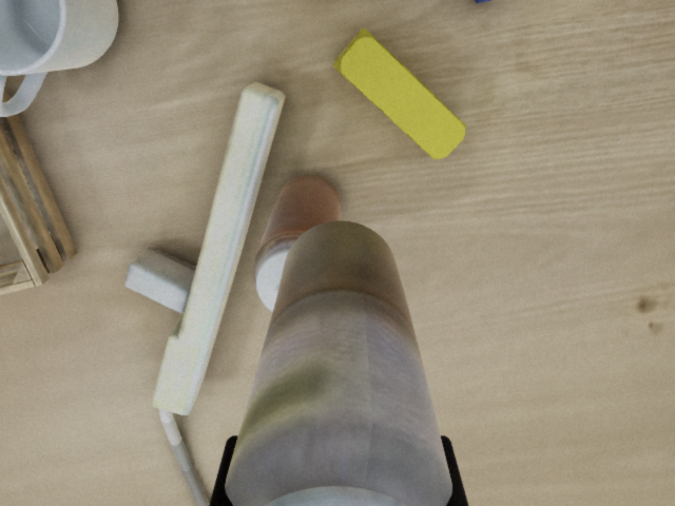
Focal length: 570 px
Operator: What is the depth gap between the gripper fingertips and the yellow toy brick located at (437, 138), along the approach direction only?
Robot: approx. 0.260 m
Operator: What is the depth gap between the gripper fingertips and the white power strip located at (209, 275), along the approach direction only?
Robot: approx. 0.272 m
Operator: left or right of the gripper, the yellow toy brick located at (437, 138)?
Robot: right
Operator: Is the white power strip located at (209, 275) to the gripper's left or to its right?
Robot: left
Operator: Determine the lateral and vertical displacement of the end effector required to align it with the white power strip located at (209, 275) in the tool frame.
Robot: 0.093 m left; 0.064 m down
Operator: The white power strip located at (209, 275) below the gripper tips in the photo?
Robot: no
